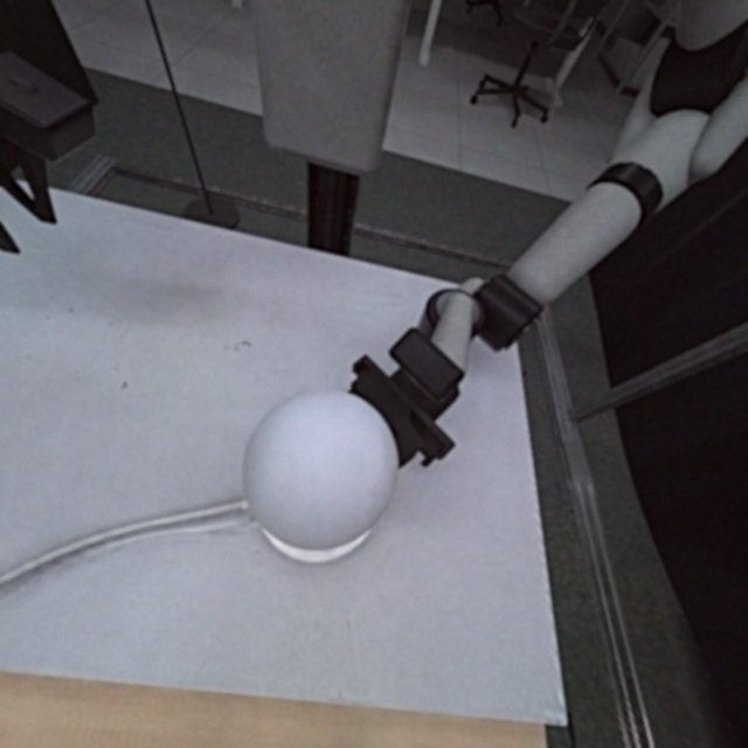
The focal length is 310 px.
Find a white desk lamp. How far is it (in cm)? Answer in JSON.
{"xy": [313, 455], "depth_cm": 13.7}
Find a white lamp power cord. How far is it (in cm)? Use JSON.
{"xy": [154, 521], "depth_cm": 27.9}
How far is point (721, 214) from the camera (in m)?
1.040
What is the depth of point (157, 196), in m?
1.339
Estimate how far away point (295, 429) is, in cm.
14.4
